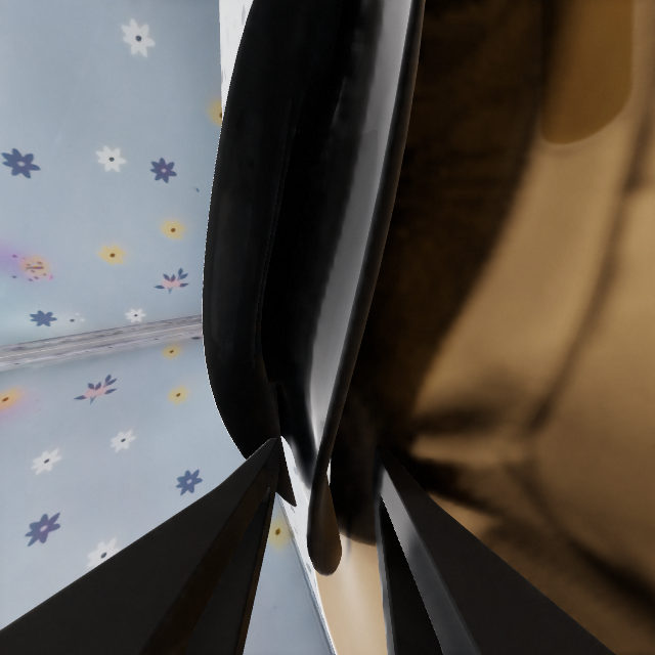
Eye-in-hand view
Question: whether pixel (520, 484) is farther from the viewer than pixel (184, 304)
Reply YES or NO.
Answer: NO.

Question: whether pixel (465, 117) is farther from the viewer than pixel (592, 44)
Reply YES or NO.
Answer: YES.

Question: whether pixel (460, 288) is farther from the viewer than pixel (176, 261)
Reply YES or NO.
Answer: NO.

Question: Quick one: depth of pixel (540, 325)? (Unit: cm) Answer in a sentence.
Answer: The scene depth at pixel (540, 325) is 6.4 cm.

Question: So how far is pixel (460, 288) from pixel (176, 261)? (Unit: cm) Answer in a sentence.
Answer: From pixel (460, 288) to pixel (176, 261) it is 65.9 cm.

